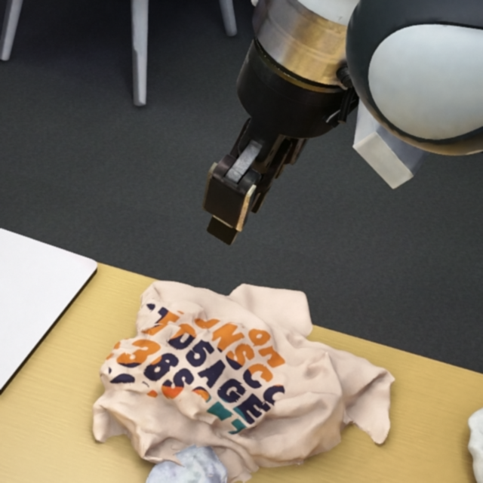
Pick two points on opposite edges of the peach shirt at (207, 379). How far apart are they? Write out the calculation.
True span ≈ 25.3 cm
Edges: (101, 365), (389, 403)
Span in the image = √((389 − 101)² + (403 − 365)²) = 290 px
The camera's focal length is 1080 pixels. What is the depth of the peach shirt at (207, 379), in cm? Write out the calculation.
Distance = focal length × true span ÷ span in the image = 1080 × 25.3 ÷ 290 = 94.2 cm
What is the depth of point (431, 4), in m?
0.514
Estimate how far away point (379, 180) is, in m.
2.423
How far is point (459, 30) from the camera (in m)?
0.511
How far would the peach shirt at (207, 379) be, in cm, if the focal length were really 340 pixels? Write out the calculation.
Distance = focal length × true span ÷ span in the image = 340 × 25.3 ÷ 290 = 29.7 cm
